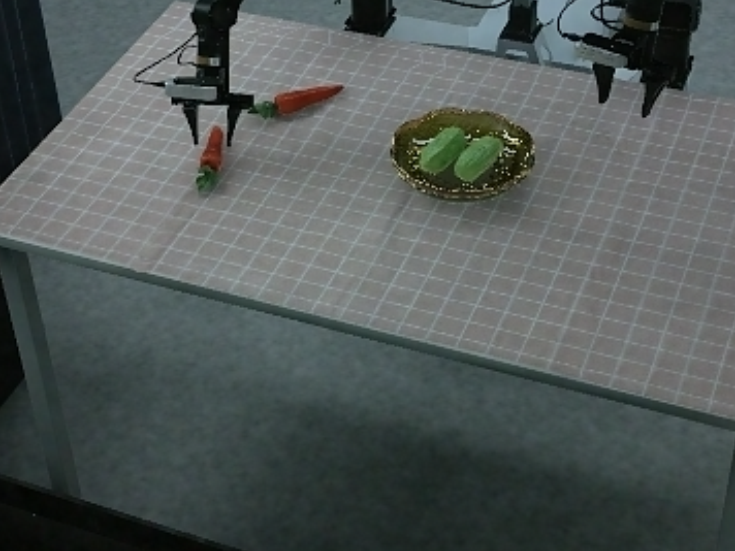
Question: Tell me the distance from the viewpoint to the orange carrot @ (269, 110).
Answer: It's roughly 2.71 m from the lens.

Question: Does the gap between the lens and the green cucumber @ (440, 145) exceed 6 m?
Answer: no

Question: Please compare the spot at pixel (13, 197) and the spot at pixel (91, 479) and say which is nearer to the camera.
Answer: The spot at pixel (13, 197) is nearer.

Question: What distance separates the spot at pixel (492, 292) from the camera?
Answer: Maybe 2.35 m.

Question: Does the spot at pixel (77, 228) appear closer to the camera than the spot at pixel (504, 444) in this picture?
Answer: yes

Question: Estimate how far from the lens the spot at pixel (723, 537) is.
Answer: I'd say 2.34 m.

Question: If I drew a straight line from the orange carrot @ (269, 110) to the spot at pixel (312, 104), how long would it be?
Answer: Approximately 0.10 m.

